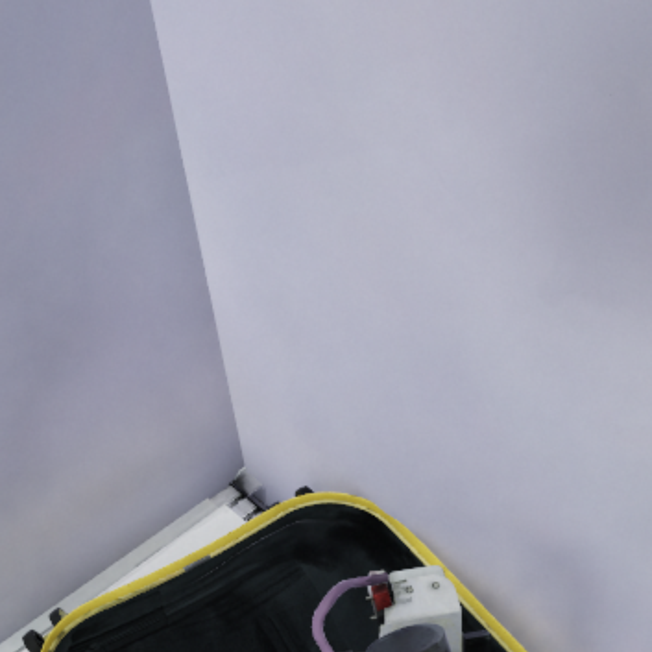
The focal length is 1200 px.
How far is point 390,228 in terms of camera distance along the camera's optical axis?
96.6cm

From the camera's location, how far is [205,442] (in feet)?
4.55

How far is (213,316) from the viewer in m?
1.30

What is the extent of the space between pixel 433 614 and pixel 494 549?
268 mm

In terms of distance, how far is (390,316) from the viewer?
3.387 feet

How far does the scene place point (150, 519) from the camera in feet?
4.53

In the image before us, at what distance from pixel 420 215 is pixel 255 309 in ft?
1.07

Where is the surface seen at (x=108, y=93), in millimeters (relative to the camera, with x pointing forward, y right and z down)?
(1073, -191, -201)

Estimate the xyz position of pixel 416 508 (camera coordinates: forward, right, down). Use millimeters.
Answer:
(1177, 89, 180)

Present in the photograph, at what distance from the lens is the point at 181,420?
4.391 ft

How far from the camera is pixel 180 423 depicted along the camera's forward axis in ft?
4.39

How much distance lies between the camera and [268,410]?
132.0 cm

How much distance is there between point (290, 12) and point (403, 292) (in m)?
0.23

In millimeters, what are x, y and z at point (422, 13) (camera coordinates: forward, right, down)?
(816, 61, -200)

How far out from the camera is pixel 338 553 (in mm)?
1204
